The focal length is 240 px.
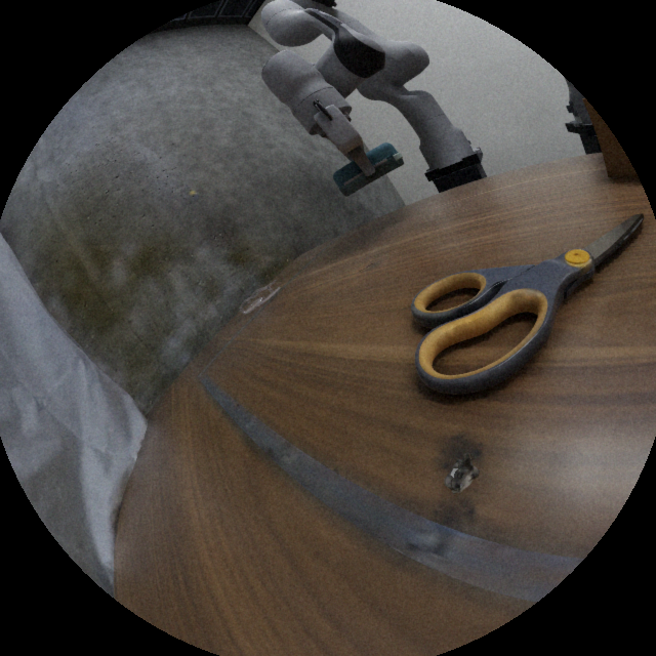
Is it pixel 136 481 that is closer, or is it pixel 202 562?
pixel 202 562

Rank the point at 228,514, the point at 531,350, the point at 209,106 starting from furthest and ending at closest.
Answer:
the point at 209,106 → the point at 228,514 → the point at 531,350

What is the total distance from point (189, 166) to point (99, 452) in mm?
785

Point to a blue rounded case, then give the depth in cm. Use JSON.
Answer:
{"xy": [350, 177], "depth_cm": 32.1}

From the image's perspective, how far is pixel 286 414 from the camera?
14.7 cm

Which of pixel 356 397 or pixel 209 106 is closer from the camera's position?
pixel 356 397

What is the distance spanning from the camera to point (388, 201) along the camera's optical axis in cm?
111.4

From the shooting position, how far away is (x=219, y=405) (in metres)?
0.224

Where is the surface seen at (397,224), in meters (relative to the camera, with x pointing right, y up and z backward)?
(0.111, 0.166, -0.347)

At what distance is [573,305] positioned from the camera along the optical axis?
0.223 ft

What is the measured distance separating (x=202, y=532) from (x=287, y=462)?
0.081m

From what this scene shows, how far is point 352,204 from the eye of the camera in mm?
946

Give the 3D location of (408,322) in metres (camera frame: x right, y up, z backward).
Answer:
(0.051, 0.004, -0.145)

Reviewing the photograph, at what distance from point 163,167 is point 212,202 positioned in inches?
8.58

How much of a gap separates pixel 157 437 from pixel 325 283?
357mm

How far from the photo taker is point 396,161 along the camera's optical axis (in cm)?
29.2

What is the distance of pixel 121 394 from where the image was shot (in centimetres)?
39.2

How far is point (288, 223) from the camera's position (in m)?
0.759

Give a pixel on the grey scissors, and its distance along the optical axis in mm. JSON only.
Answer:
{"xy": [475, 319], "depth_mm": 93}
